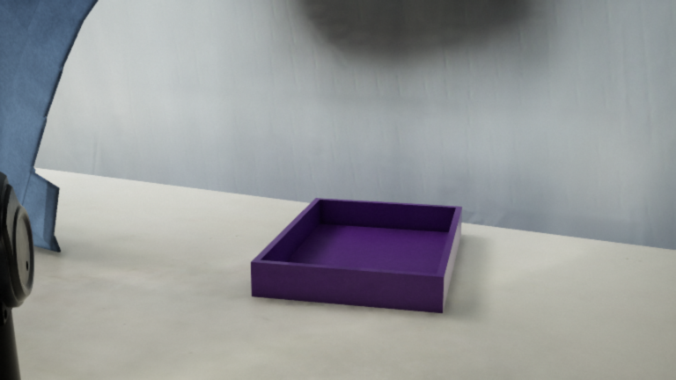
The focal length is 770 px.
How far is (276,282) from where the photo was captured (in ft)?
2.654

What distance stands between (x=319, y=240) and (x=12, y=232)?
0.602m

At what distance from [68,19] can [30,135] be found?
156 mm

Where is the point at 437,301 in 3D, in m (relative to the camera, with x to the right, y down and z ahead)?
(0.100, 0.112, 0.775)

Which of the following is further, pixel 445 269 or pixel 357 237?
pixel 357 237

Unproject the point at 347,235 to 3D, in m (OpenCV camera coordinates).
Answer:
(0.012, 0.060, 1.021)

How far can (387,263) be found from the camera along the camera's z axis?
2.993 ft

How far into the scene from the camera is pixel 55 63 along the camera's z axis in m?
0.873

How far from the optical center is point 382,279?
78.2 cm

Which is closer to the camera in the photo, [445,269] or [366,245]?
[445,269]

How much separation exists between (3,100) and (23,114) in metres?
0.044

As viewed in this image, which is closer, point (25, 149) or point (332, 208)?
point (25, 149)

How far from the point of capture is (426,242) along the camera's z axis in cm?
99.2

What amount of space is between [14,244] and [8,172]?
0.596m

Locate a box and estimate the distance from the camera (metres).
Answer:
(382,234), 1.026 metres

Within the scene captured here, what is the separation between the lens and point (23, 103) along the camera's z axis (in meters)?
0.918

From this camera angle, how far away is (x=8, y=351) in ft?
1.454

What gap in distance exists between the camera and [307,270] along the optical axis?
798 mm
